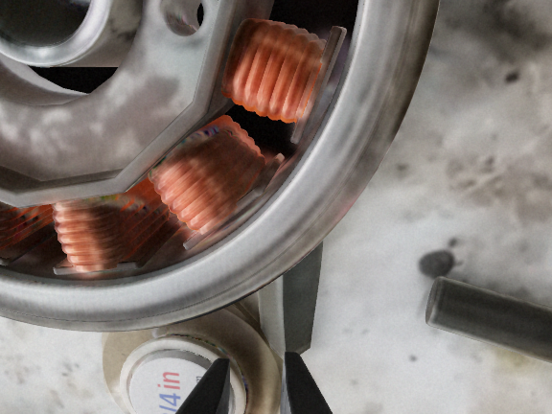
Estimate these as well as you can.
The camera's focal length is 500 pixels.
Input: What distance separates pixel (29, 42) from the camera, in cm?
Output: From the lens, pixel (29, 42) is about 8 centimeters away.
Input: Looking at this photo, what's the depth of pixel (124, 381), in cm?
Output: In camera coordinates, pixel (124, 381) has a depth of 13 centimeters.
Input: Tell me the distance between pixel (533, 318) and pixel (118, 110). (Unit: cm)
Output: Pixel (118, 110) lies at a distance from pixel (533, 318) of about 9 centimeters.
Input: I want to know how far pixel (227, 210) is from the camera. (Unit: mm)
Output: The camera is separated from pixel (227, 210) by 73 millimeters.
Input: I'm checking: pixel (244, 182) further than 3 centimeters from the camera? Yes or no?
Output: yes
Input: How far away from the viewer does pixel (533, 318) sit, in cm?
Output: In this image, the depth of pixel (533, 318) is roughly 10 centimeters.
